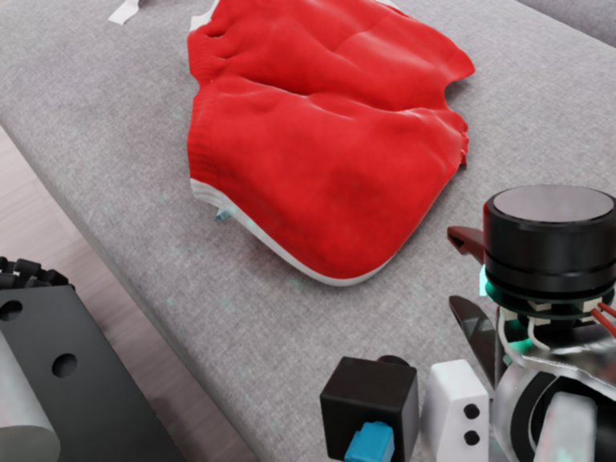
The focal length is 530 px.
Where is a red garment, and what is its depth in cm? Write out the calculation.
Position in the image: (359, 103)
Opposite edges: (187, 143), (468, 143)
Span in pixels = 468 - 187 = 281 px
Real span ≈ 21.8 cm
Distance = focal length · real span / span in pixels = 530 · 21.8 / 281 = 41.1 cm
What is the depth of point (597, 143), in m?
0.436
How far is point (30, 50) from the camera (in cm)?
59.4
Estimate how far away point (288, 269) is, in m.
0.402
